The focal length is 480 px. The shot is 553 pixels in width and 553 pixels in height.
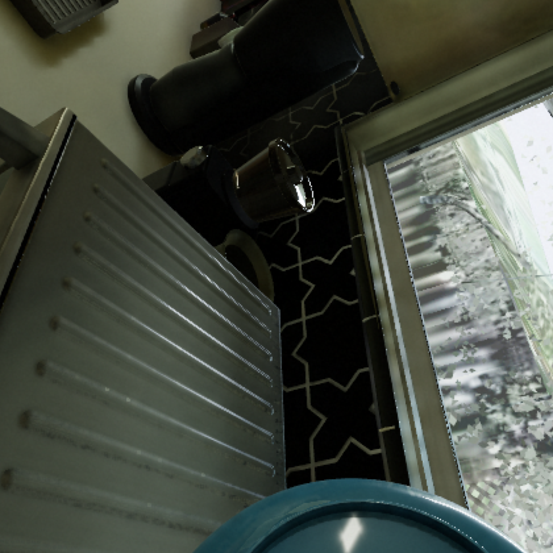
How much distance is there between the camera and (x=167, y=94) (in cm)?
89.2

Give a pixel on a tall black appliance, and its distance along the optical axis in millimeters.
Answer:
(202, 77), 869 millimeters

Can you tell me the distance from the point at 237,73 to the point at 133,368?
2.228 ft

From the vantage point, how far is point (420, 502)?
0.117 m

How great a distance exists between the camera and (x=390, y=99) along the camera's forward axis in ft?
2.931

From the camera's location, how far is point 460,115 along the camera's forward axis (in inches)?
33.98

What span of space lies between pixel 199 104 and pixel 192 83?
0.037 m

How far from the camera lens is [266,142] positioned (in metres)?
1.033

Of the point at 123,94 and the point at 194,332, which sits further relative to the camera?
the point at 123,94

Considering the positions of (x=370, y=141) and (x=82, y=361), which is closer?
(x=82, y=361)

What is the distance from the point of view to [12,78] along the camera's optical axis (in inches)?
26.37

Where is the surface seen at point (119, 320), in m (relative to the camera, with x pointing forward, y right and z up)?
(0.325, -0.105, -0.030)

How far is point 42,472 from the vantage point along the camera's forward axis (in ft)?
0.800

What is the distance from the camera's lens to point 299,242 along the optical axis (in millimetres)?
811

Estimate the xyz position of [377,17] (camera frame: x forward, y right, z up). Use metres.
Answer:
(0.752, 0.160, 0.410)

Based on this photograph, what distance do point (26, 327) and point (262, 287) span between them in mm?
493

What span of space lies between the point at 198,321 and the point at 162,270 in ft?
0.176

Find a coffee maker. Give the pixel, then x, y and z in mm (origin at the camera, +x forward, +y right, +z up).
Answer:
[286, 46], at (791, 17, 380)

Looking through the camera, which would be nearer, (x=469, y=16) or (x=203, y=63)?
(x=469, y=16)
